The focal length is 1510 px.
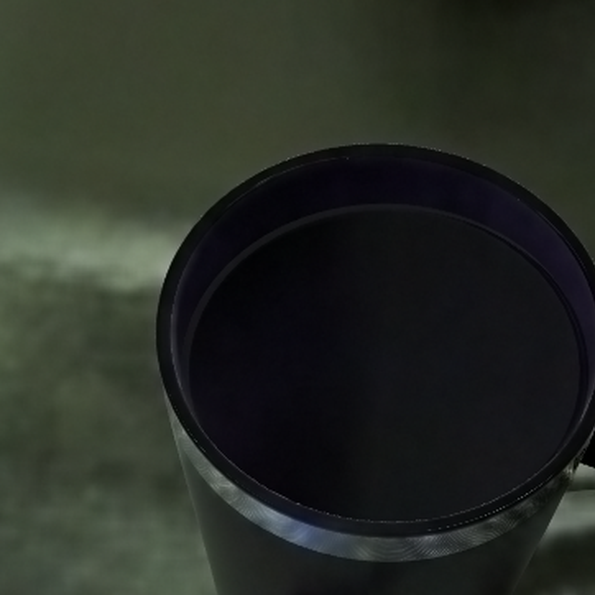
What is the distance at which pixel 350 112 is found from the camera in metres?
0.427

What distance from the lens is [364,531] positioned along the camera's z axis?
26.2 cm

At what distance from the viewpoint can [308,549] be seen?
27.4 cm

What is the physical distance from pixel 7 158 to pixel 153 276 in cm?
5.8

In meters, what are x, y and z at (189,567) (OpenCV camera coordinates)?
(-0.031, 0.078, 0.433)

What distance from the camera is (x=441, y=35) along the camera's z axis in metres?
0.395

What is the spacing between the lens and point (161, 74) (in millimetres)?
431

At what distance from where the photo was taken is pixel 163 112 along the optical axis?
1.459 feet

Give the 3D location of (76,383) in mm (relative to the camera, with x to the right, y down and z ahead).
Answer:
(-68, 27, 466)

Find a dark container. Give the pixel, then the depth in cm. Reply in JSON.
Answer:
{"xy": [392, 490], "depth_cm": 27.9}

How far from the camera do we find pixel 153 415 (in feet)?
1.511

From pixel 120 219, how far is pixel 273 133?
67 millimetres

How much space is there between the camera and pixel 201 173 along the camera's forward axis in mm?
465
